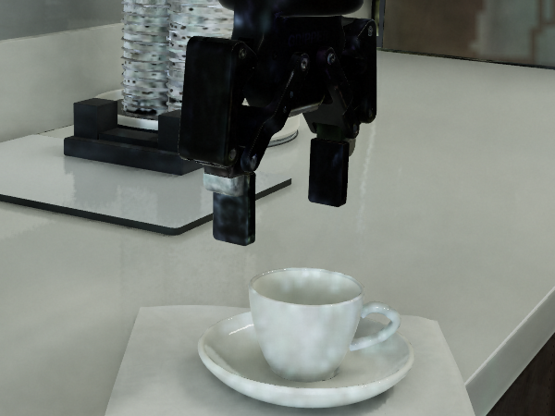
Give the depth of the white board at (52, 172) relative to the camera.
104.0cm.

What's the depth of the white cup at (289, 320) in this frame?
60.0cm.

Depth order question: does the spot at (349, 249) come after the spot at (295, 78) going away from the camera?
Yes.

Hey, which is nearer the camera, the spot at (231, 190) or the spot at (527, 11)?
The spot at (231, 190).

